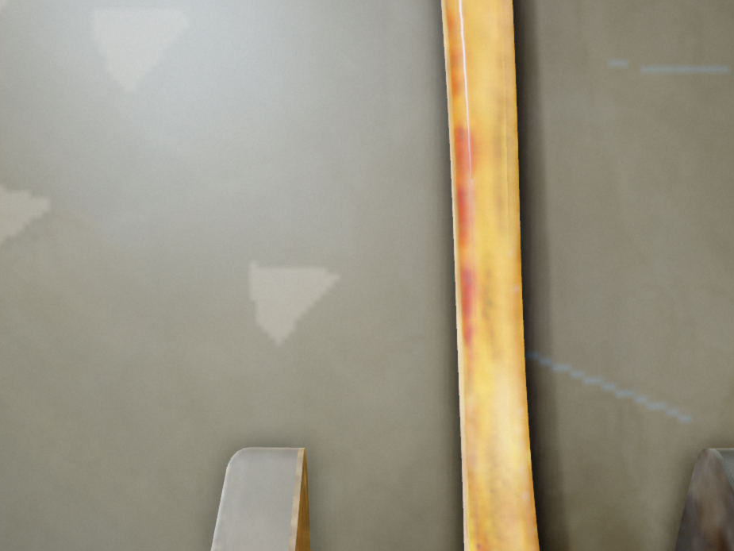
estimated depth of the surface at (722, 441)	10.0 centimeters.
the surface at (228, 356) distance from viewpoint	11.0 centimeters.
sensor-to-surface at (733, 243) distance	10.4 centimeters.
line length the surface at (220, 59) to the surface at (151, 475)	5.6 centimeters.
